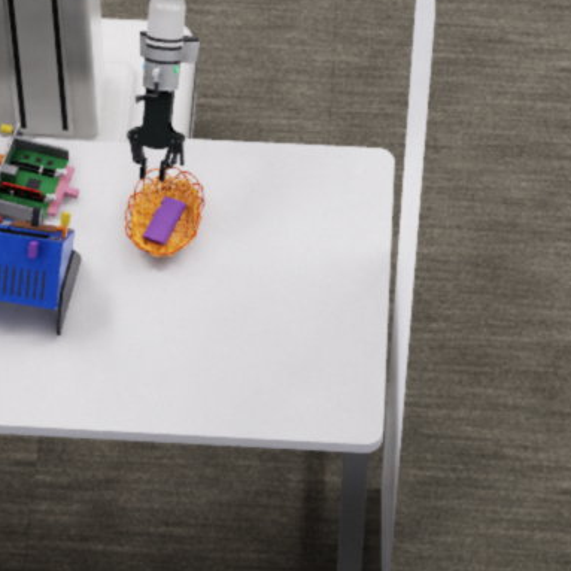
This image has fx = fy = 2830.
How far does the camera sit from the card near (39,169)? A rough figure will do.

About 4.6 m.

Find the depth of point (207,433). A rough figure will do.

Close to 4.3 m.

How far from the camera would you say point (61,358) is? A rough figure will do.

About 4.4 m.

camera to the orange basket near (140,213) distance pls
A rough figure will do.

About 4.6 m.

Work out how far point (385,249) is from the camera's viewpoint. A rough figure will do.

Somewhere near 4.6 m.

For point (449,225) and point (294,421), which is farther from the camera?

Looks like point (449,225).

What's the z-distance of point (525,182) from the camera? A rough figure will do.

5.6 m.

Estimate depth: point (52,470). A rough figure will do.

Somewhere near 5.2 m.

